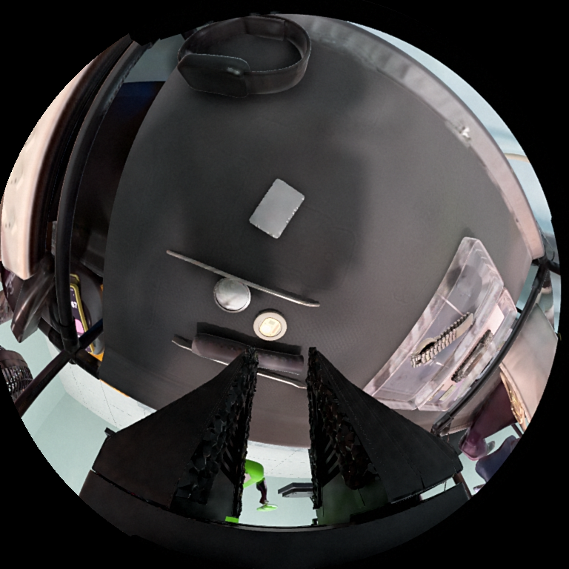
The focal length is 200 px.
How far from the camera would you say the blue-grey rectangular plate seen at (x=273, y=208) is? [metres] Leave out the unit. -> 0.108
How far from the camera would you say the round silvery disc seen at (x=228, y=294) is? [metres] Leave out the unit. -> 0.126
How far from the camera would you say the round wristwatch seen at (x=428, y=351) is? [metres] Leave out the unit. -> 0.142
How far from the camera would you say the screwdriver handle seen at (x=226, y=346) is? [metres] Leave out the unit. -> 0.126
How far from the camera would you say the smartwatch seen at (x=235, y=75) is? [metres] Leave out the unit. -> 0.060
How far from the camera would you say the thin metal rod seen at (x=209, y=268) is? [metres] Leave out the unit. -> 0.117
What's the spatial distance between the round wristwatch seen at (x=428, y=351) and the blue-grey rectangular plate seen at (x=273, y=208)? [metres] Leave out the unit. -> 0.171
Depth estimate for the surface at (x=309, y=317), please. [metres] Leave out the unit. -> 0.136
